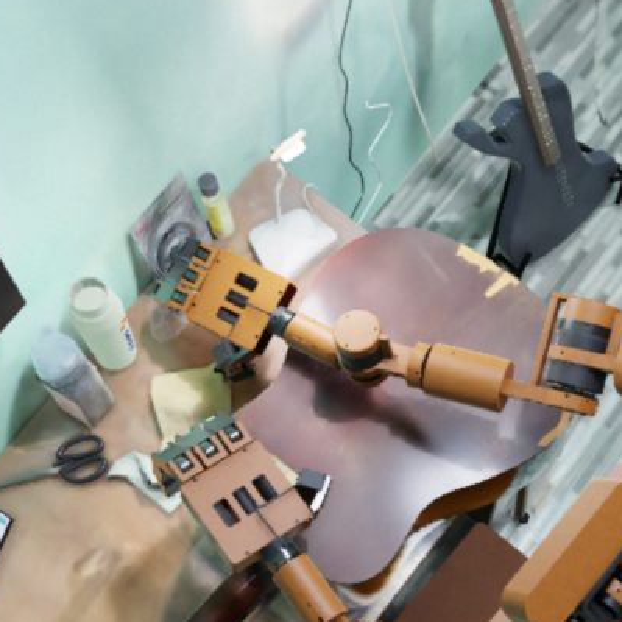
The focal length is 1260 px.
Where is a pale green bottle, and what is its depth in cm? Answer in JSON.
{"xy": [111, 346], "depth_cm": 190.0}
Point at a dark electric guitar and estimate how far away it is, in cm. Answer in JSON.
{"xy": [544, 186], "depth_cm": 261.9}
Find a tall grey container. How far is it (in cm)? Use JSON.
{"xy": [86, 395], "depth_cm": 185.9}
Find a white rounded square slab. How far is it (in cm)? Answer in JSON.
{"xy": [281, 240], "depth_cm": 203.5}
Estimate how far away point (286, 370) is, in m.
1.836
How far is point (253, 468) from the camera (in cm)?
156.3
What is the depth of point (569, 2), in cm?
308.5
